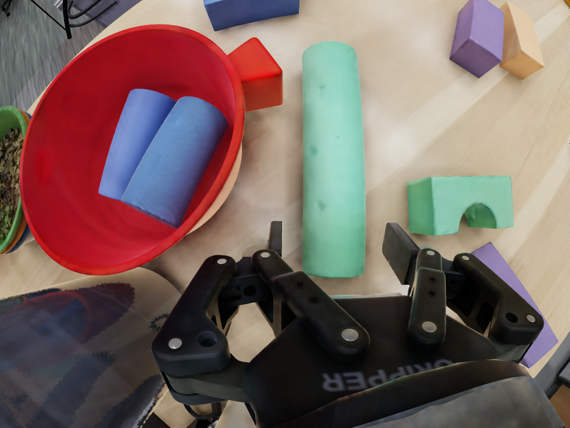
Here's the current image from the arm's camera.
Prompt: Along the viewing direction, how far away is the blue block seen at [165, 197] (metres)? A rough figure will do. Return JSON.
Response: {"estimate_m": 0.14}

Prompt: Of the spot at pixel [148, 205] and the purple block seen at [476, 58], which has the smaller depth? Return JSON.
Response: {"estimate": "spot at pixel [148, 205]"}

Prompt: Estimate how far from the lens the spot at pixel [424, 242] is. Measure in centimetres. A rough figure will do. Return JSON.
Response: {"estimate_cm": 19}

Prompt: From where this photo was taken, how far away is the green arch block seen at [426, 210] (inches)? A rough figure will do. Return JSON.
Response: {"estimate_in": 6}

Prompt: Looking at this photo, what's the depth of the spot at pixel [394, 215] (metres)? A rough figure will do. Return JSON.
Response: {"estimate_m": 0.19}

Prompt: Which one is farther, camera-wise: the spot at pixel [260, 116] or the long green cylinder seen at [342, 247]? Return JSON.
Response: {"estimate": "spot at pixel [260, 116]"}

